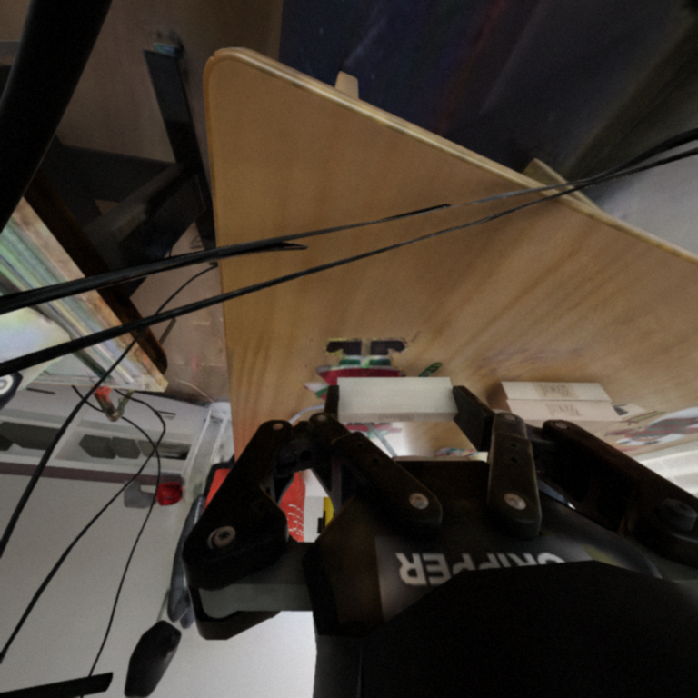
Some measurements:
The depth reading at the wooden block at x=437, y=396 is 0.157 metres.
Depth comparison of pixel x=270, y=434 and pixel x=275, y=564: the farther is pixel x=270, y=434.
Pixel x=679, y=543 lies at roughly 0.062 metres from the camera.
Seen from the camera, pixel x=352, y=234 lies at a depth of 0.099 metres.
